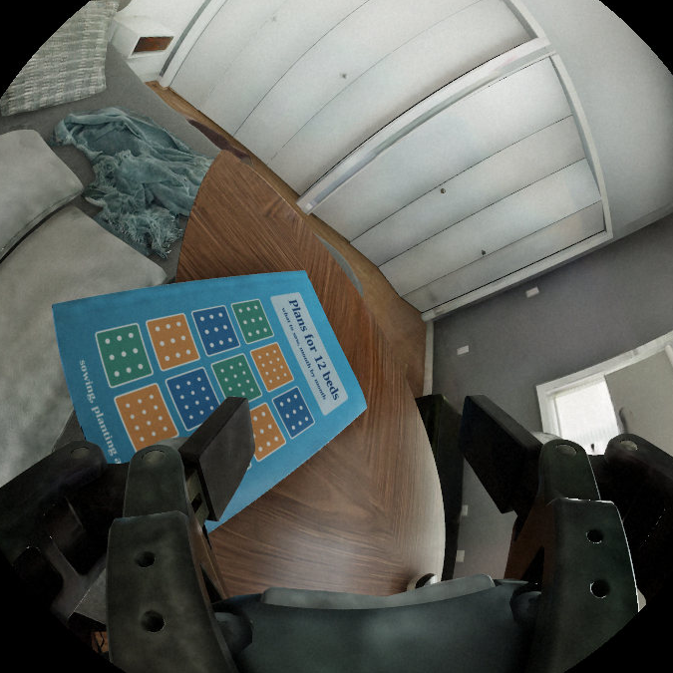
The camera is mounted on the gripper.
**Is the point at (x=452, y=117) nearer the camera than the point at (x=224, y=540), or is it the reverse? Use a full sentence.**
Out of the point at (x=452, y=117) and the point at (x=224, y=540), closest to the camera is the point at (x=224, y=540).

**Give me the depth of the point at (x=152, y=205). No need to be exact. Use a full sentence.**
From the lens, the point at (x=152, y=205) is about 0.60 m away.

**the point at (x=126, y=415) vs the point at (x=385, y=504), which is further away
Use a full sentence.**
Comparing how far the point at (x=126, y=415) and the point at (x=385, y=504) are from the camera, the farther is the point at (x=385, y=504).

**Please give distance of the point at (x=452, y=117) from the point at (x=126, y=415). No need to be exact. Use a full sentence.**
In the real scene, the point at (x=452, y=117) and the point at (x=126, y=415) are separated by 2.01 m, point to point.

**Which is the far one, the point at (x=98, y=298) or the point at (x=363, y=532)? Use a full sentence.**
Of the pair the point at (x=98, y=298) and the point at (x=363, y=532), the one farther out is the point at (x=363, y=532).

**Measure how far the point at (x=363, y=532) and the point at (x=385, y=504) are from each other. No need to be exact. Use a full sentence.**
As the crow flies, the point at (x=363, y=532) to the point at (x=385, y=504) is 0.05 m.

